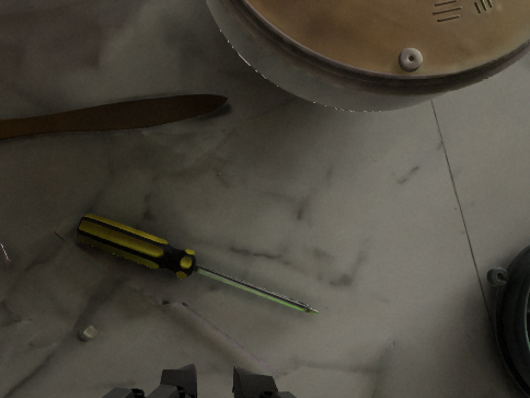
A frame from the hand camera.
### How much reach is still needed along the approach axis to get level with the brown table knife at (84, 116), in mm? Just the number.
92

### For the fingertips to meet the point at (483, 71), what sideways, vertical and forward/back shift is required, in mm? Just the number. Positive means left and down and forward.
[-123, -132, 13]

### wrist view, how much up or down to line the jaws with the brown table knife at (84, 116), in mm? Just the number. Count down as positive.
-125

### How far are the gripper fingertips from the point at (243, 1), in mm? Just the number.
161

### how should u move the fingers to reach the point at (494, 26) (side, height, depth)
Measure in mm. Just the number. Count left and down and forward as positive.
[-123, -149, 7]

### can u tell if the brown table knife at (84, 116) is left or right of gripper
left

